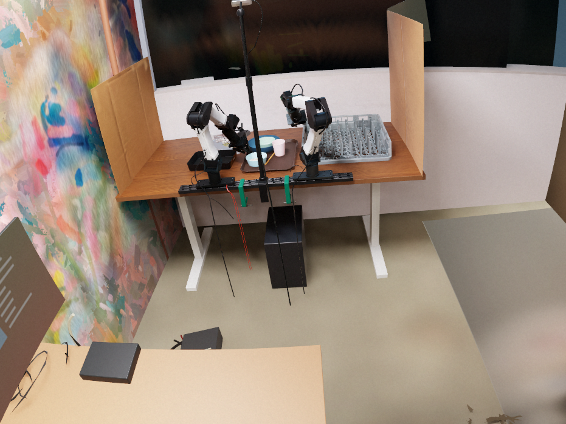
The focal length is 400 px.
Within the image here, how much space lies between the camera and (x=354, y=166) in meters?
2.099

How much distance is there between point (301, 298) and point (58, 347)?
1.483 metres

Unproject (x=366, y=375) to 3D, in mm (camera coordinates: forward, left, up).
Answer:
(1846, -405, -821)

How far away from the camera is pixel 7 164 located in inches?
50.76

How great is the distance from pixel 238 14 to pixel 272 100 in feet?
3.423

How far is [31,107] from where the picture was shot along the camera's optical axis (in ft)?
4.649

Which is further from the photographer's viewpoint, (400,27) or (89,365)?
(400,27)

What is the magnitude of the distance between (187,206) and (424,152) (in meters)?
1.688

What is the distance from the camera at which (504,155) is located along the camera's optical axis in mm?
2680

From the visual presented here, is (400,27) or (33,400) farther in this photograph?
(400,27)

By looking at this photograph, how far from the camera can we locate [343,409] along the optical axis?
170.3 centimetres

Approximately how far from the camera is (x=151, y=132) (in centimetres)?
253.1

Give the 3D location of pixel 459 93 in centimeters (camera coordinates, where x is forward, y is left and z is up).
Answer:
(245.3, -119.9, 81.5)

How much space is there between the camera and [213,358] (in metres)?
1.124

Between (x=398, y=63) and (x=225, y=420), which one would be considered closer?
(x=225, y=420)

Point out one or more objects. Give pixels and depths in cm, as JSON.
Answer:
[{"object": "grey dishwasher rack", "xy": [347, 141], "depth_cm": 235.1}, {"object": "dark brown tray", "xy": [274, 163], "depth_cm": 222.3}]

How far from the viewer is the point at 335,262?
2.612 meters

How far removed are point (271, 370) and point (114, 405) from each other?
0.476 m
